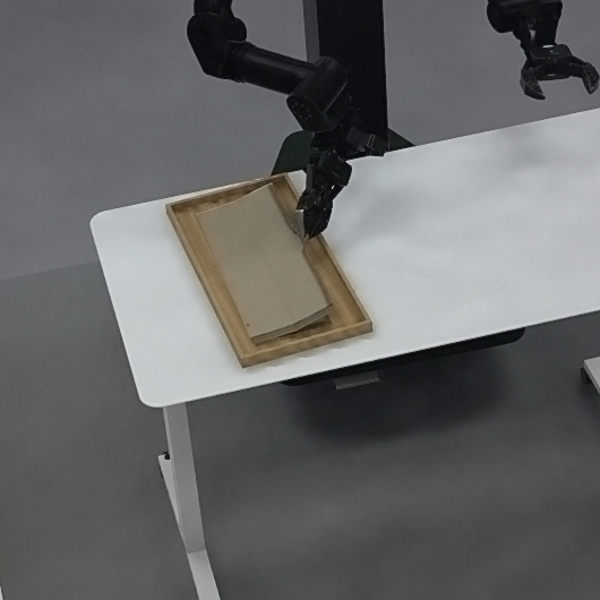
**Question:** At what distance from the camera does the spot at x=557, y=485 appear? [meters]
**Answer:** Close to 4.88 meters.

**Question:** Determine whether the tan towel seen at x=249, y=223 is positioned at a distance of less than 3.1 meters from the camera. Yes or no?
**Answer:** No

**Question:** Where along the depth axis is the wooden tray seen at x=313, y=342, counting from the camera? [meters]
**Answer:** 4.09 meters from the camera.

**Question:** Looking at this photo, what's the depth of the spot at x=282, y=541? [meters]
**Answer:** Roughly 4.80 meters.

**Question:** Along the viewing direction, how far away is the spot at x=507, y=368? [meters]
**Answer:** That's 5.17 meters.

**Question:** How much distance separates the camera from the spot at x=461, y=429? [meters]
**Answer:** Depth: 5.03 meters.

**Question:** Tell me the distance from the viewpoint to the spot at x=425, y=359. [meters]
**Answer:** Somewhere near 5.00 meters.

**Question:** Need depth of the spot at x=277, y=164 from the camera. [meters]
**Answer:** 5.27 meters from the camera.

